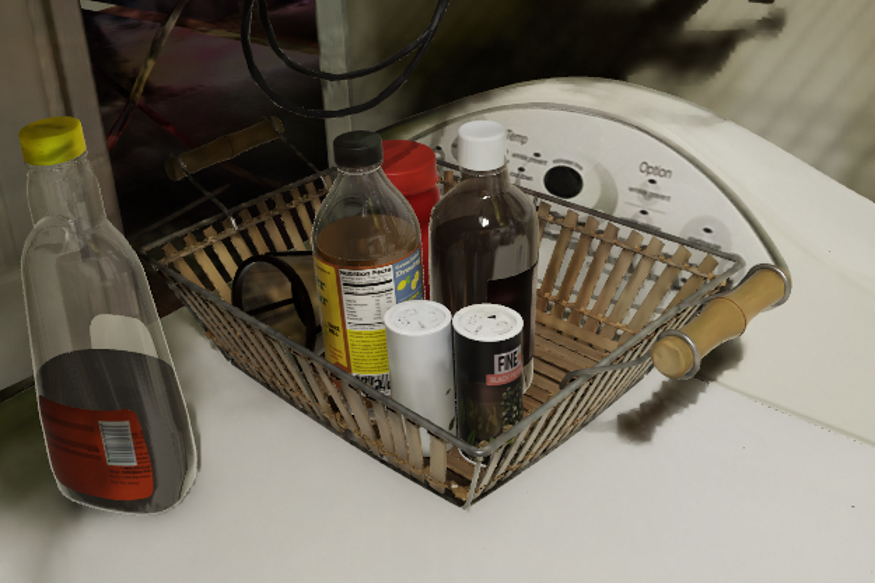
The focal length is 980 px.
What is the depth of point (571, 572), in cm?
52.9
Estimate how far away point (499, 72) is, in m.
1.135
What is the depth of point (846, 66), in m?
0.876
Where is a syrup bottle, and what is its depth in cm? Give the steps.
Position in the image: (112, 398)
Endpoints: (30, 351), (159, 321)
Apparent span = √((159 − 30)² + (351 − 321)²) = 132 px
Physical span ≈ 8.1 cm
Depth = focal length × physical span ÷ apparent span = 980 × 8.1 ÷ 132 = 60.1 cm
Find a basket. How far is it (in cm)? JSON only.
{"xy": [662, 351], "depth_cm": 46.4}
